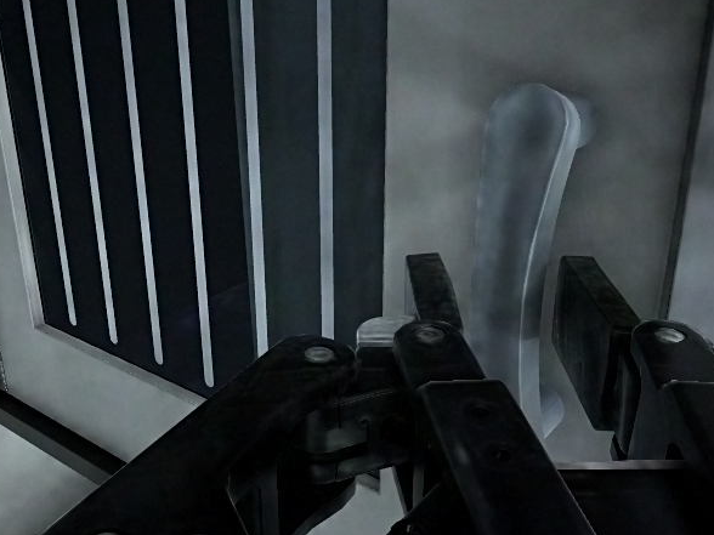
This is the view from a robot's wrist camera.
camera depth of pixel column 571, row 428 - 20.5 centimetres
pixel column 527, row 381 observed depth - 17.6 centimetres
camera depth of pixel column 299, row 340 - 12.4 centimetres
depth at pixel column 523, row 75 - 18.4 centimetres
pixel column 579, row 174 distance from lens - 18.3 centimetres
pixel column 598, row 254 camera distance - 18.6 centimetres
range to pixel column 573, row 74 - 17.7 centimetres
